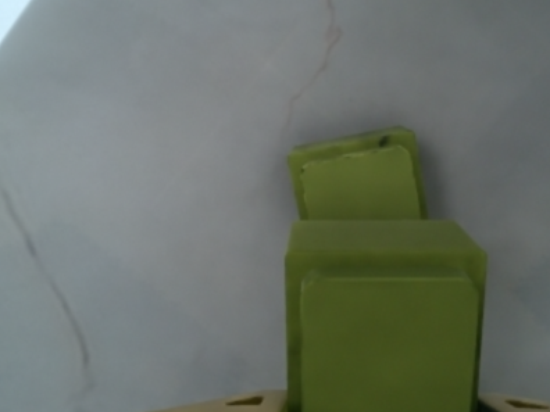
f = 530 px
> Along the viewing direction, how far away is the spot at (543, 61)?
13.7 cm
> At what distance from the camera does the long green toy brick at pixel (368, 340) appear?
7.9 cm
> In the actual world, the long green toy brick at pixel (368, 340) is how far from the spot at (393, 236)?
1.9 cm
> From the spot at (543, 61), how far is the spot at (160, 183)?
11.1 cm
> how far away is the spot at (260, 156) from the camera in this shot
15.0 cm
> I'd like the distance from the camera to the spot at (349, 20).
14.0 cm
